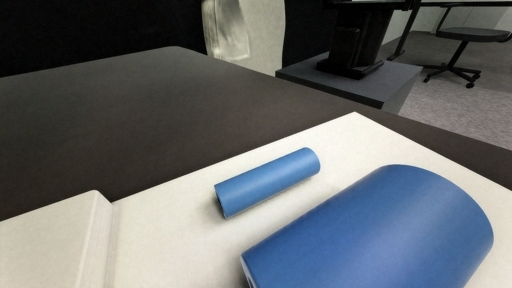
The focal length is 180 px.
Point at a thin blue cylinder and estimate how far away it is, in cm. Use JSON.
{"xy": [240, 197], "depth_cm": 7.1}
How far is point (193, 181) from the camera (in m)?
0.094
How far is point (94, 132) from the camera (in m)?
0.145
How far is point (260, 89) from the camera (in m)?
0.197
